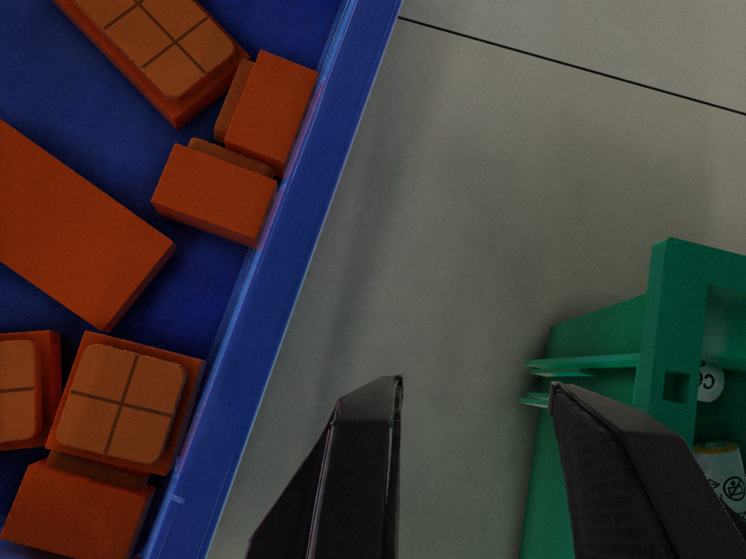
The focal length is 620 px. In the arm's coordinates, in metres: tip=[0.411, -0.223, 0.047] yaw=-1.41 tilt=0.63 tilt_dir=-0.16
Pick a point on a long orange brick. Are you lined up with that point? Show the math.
Long orange brick: pixel (60, 247)
Going straight down, the gripper lands at: (366, 383)
Gap right in the image ~ -0.092 m
Gap up in the image ~ 0.034 m
Image right, in the arm's axes = (cos(yaw), sin(yaw)) = (cos(-1.41), sin(-1.41)) = (0.160, -0.987)
Image up, in the arm's axes = (-sin(yaw), cos(yaw)) = (0.987, 0.160)
Move = gap right * image right + gap up * image up = -0.092 * (0.160, -0.987) + 0.034 * (0.987, 0.160) = (0.019, 0.096) m
Target = tip + move = (0.411, -0.223) + (0.019, 0.096) = (0.430, -0.127) m
Length of the move = sqrt(0.019**2 + 0.096**2) = 0.098 m
Lined up (within 0.02 m)? 0.098 >= 0.02, so no
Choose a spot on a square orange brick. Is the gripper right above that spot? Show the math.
Square orange brick: pixel (148, 385)
Going straight down, the gripper lands at: (366, 383)
Gap right in the image ~ -0.063 m
Gap up in the image ~ -0.003 m
Image right, in the arm's axes = (cos(yaw), sin(yaw)) = (cos(-1.41), sin(-1.41)) = (0.160, -0.987)
Image up, in the arm's axes = (-sin(yaw), cos(yaw)) = (0.987, 0.160)
Move = gap right * image right + gap up * image up = -0.063 * (0.160, -0.987) + (-0.003) * (0.987, 0.160) = (-0.013, 0.062) m
Target = tip + move = (0.411, -0.223) + (-0.013, 0.062) = (0.398, -0.161) m
Length of the move = sqrt((-0.013)**2 + 0.062**2) = 0.063 m
Lined up (within 0.02 m)? 0.063 >= 0.02, so no
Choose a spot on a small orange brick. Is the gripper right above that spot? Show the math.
Small orange brick: pixel (195, 185)
Going straight down, the gripper lands at: (366, 383)
Gap right in the image ~ -0.057 m
Gap up in the image ~ 0.055 m
Image right, in the arm's axes = (cos(yaw), sin(yaw)) = (cos(-1.41), sin(-1.41)) = (0.160, -0.987)
Image up, in the arm's axes = (-sin(yaw), cos(yaw)) = (0.987, 0.160)
Move = gap right * image right + gap up * image up = -0.057 * (0.160, -0.987) + 0.055 * (0.987, 0.160) = (0.045, 0.065) m
Target = tip + move = (0.411, -0.223) + (0.045, 0.065) = (0.456, -0.158) m
Length of the move = sqrt(0.045**2 + 0.065**2) = 0.079 m
Lined up (within 0.02 m)? 0.079 >= 0.02, so no
